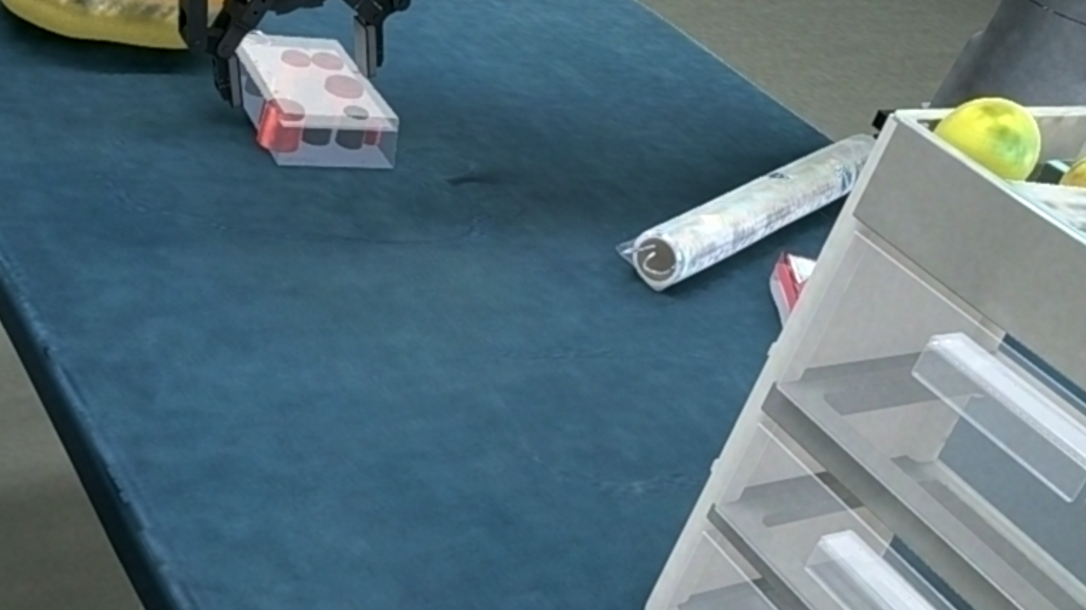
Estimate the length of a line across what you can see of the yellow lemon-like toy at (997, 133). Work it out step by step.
Real size ≈ 3.3 cm
Edge pixels: (957, 107), (1037, 160)
Size in the image = √((1037 - 957)² + (160 - 107)²) = 96 px
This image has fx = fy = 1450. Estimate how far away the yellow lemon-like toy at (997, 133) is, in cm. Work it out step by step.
Depth = focal length · real size / size in the image = 1450 · 3.3 / 96 = 49.8 cm
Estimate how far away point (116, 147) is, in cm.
88.4
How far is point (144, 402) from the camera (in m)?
0.68
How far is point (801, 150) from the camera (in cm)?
112.1
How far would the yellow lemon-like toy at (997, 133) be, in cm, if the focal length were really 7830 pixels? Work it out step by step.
Depth = focal length · real size / size in the image = 7830 · 3.3 / 96 = 269.2 cm
